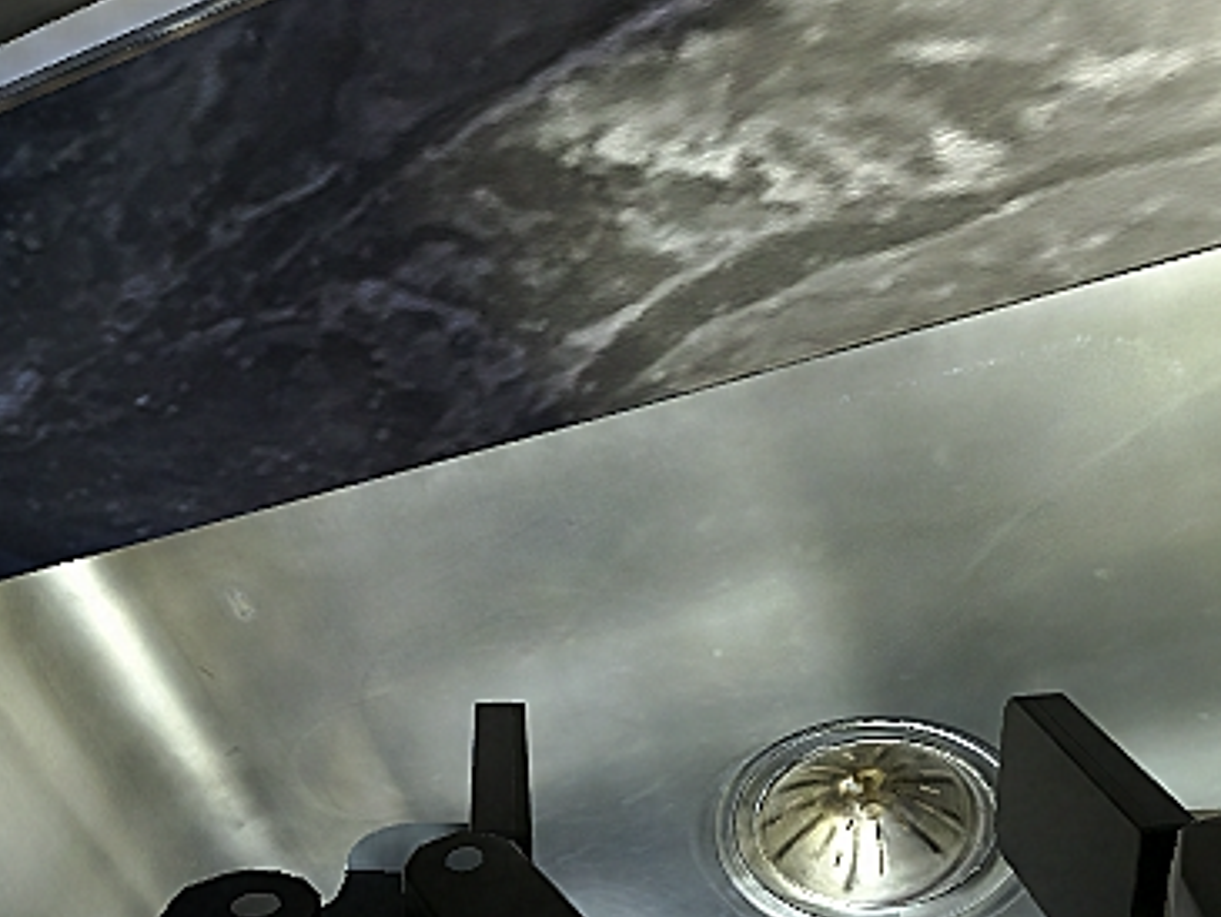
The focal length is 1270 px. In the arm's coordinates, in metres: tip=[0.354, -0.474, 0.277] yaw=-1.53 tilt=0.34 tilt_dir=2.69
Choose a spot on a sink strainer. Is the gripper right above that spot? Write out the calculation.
Sink strainer: pixel (908, 841)
Spot straight below the gripper: (747, 210)
Error right in the picture: about 0.089 m
Error up in the picture: about -0.270 m
Picture right, in the arm's axes = (cos(yaw), sin(yaw)) = (cos(-1.53), sin(-1.53)) = (0.041, -0.999)
Picture up, in the arm's axes = (-sin(yaw), cos(yaw)) = (0.999, 0.041)
Move = error right * picture right + error up * picture up = 0.089 * (0.041, -0.999) + (-0.270) * (0.999, 0.041) = (-0.266, -0.100) m
New position = tip + move = (0.354, -0.474) + (-0.266, -0.100) = (0.088, -0.574) m
Length of the move = sqrt((-0.266)^2 + (-0.100)^2) = 0.284 m
Lined up (within 0.02 m)? 0.284 >= 0.02, so no
